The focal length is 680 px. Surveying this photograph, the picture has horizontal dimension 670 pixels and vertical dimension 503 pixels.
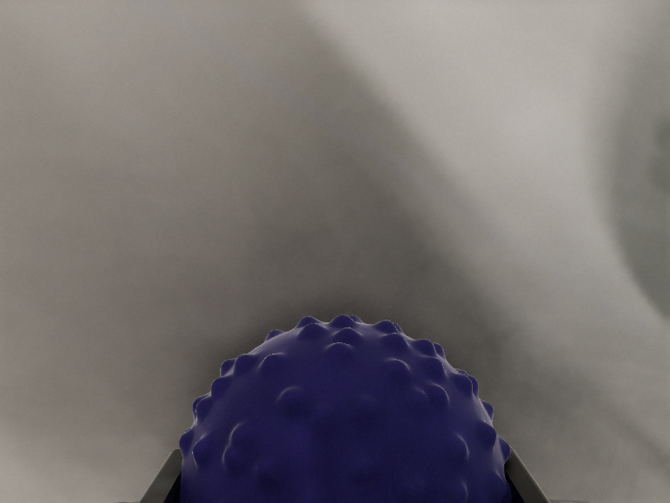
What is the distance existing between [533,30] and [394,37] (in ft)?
0.124

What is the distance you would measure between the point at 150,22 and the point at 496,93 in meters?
0.096

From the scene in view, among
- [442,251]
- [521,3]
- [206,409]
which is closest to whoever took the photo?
[206,409]

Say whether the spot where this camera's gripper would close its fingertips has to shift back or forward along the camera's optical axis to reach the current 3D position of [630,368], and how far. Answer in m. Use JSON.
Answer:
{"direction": "forward", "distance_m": 0.022}

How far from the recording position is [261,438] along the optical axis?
14.5cm

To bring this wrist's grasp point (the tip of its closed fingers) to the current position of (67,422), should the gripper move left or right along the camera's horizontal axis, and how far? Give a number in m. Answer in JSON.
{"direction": "left", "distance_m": 0.088}

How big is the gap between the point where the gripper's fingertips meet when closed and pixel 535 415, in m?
0.068

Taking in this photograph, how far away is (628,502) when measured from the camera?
9.06 inches

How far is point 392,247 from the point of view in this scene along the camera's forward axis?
0.664 feet

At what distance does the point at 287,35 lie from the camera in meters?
0.184

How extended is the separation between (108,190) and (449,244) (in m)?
0.101

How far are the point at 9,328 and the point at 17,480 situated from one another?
0.178 ft

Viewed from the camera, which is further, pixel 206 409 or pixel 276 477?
pixel 206 409

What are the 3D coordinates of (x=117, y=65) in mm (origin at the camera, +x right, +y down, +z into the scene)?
(-59, -51, 186)

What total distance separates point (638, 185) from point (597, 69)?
0.036 meters

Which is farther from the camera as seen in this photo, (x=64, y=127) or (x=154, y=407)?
(x=154, y=407)

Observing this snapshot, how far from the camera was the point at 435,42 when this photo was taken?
0.608 ft

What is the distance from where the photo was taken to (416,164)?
0.195 metres

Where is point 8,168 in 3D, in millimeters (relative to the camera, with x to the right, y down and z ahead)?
(-93, -23, 194)

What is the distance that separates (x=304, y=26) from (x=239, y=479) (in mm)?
116

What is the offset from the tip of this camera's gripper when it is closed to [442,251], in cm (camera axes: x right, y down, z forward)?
(3.0, -6.2, 0.9)

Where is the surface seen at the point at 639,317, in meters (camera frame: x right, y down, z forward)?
(0.094, 0.020, 0.210)

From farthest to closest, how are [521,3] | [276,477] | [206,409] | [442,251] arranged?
[442,251], [521,3], [206,409], [276,477]

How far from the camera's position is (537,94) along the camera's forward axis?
0.190m

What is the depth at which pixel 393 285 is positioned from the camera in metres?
0.206

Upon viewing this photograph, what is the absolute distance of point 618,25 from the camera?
185mm

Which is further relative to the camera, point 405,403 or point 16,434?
point 16,434
